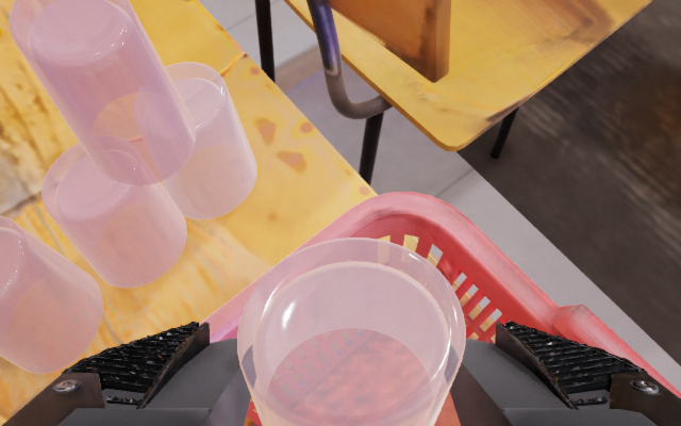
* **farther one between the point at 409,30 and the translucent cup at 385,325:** point at 409,30
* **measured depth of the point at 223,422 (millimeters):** 123
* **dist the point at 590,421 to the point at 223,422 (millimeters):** 73
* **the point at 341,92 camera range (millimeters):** 554
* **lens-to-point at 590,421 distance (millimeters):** 105
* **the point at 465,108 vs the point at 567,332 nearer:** point at 567,332
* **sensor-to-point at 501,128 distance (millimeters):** 1021
